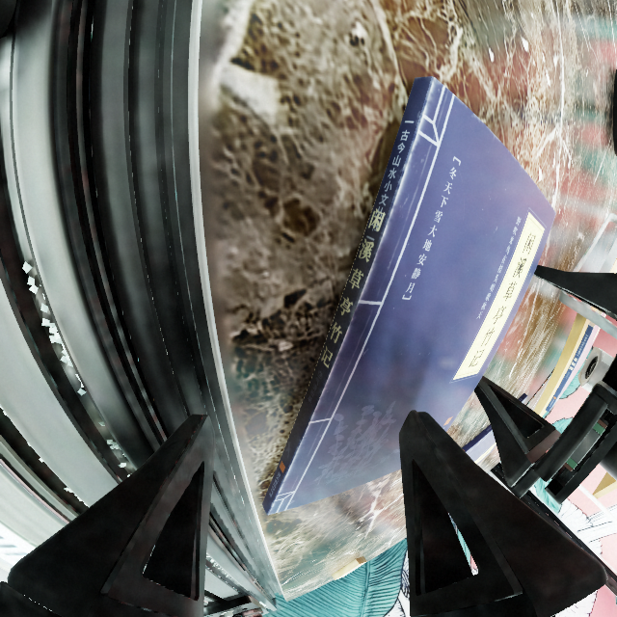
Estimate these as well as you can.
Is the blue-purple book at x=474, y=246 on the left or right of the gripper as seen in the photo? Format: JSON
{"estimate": "right"}

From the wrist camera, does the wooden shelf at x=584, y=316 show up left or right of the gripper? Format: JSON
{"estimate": "right"}

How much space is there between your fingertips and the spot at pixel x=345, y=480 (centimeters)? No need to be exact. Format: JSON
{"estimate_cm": 7}

